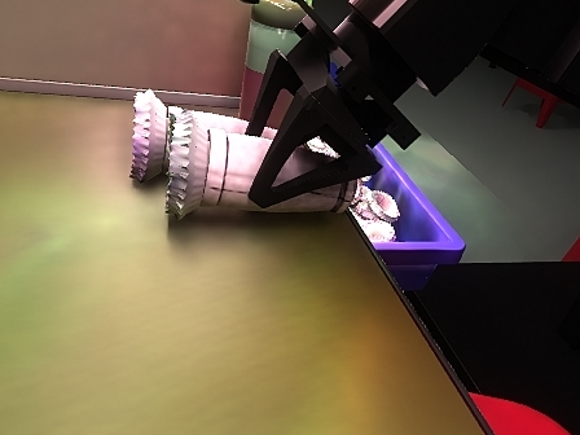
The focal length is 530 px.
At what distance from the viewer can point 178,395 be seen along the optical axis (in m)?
0.242

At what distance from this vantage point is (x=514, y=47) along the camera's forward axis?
31.1 cm

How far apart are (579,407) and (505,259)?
2.973 feet

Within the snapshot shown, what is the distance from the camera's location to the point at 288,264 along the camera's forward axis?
0.340m

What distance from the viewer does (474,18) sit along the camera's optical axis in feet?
0.936

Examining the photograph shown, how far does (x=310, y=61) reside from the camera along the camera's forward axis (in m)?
0.311

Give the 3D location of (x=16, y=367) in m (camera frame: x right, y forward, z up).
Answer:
(-0.123, 0.240, -0.067)

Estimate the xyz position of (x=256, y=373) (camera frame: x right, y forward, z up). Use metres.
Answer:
(-0.016, 0.260, -0.076)

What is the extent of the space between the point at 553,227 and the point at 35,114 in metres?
2.002

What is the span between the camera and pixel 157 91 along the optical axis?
52.3 cm

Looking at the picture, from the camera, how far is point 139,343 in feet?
0.865

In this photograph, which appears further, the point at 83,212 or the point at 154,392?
the point at 83,212

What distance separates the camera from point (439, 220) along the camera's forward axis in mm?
806

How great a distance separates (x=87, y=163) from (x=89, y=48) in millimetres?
143

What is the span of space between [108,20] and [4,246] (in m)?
0.257

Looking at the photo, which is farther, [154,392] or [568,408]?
[568,408]

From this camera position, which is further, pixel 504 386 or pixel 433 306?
pixel 433 306

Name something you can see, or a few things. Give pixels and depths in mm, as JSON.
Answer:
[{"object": "serrated ring", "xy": [148, 139], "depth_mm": 364}]
